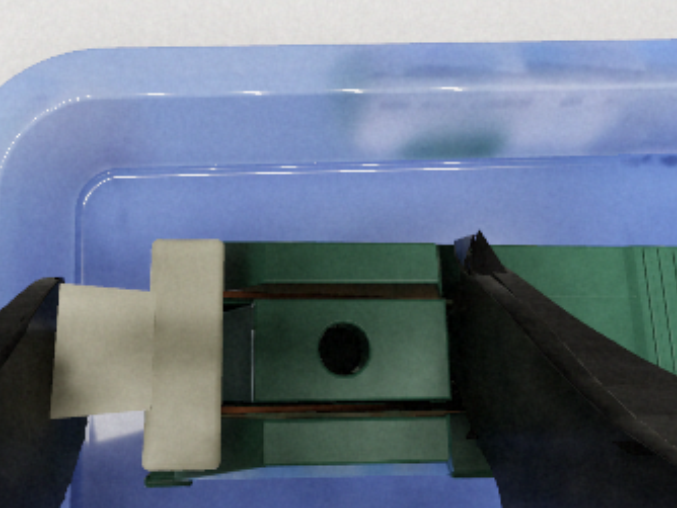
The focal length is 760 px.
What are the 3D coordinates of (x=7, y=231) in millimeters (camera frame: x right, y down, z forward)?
(-73, -5, 165)

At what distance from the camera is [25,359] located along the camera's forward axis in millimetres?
95

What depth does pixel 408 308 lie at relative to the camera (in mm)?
114

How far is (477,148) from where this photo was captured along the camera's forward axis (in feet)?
0.66

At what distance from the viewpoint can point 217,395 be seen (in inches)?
4.23

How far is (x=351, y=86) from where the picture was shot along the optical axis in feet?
0.57

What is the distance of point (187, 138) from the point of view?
0.18 metres

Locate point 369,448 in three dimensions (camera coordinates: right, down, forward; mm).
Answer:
(4, 27, 109)

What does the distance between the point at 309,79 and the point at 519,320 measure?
92 millimetres

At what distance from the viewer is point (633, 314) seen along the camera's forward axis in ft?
0.46

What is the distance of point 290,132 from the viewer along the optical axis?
186 mm

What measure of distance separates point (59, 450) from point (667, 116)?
162mm

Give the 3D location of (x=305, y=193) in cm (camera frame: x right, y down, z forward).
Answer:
(-0.9, -1.6, 19.9)

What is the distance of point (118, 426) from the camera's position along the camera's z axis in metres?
0.19
